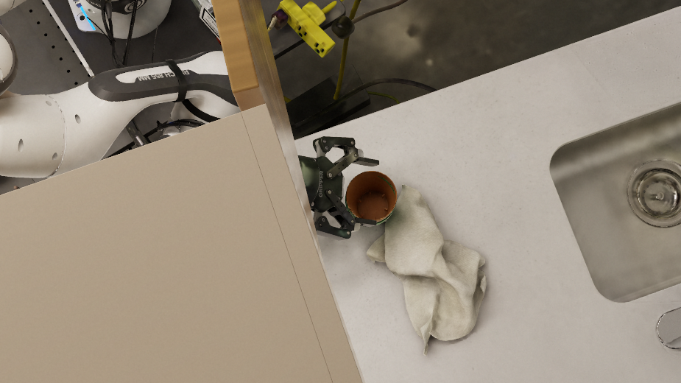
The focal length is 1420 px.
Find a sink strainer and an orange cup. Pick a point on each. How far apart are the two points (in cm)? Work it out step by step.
Sink strainer: pixel (665, 199), depth ≈ 239.3 cm
Orange cup: pixel (366, 197), depth ≈ 220.4 cm
Difference across the image ≈ 50.3 cm
Depth difference = 239.3 - 220.4 = 18.9 cm
Total distance = sqrt(difference across the image^2 + depth difference^2) = sqrt(50.3^2 + 18.9^2) = 53.7 cm
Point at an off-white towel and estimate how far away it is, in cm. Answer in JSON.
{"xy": [431, 275], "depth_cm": 214.7}
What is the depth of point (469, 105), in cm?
226.3
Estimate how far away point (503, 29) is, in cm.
320.5
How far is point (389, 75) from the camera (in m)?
3.18
